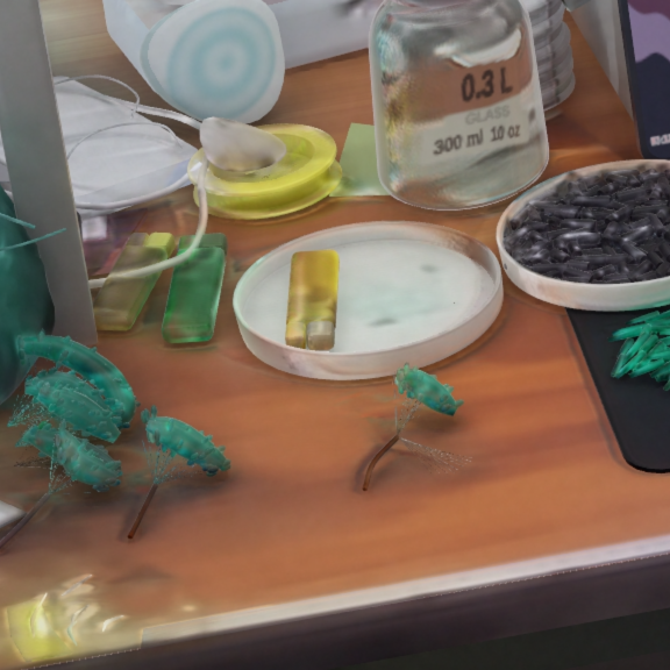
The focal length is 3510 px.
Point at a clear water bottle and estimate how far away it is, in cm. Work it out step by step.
Position in the image: (460, 109)
Endpoints: (451, 6), (466, 209)
Span in the image = sqrt((466 - 451)**2 + (209 - 6)**2) = 204 px
True span ~ 9.6 cm
Depth = focal length * true span / span in the image = 3510 * 9.6 / 204 = 165.2 cm
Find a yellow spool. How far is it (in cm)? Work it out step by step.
Position in the image: (282, 182)
Endpoints: (188, 164), (340, 178)
Span in the image = sqrt((340 - 188)**2 + (178 - 164)**2) = 153 px
True span ~ 7.2 cm
Depth = focal length * true span / span in the image = 3510 * 7.2 / 153 = 165.2 cm
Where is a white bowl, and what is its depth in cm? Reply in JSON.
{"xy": [657, 294], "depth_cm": 150.5}
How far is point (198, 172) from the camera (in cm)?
164.3
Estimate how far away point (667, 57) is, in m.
1.609
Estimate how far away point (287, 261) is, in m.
1.577
